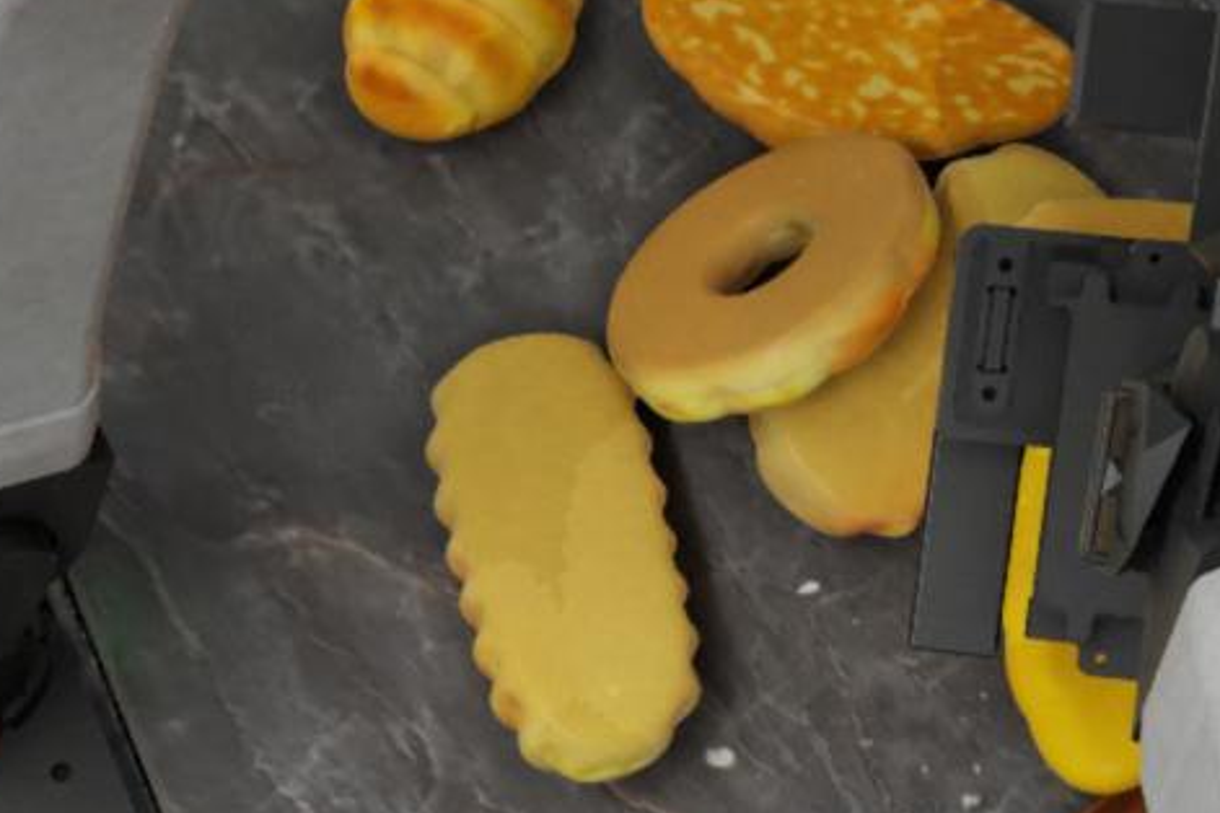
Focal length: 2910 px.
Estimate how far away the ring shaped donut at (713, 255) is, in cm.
82.2
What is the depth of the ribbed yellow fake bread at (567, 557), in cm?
83.5
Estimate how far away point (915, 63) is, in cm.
87.0
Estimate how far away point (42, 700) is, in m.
0.832
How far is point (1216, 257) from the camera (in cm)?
55.5
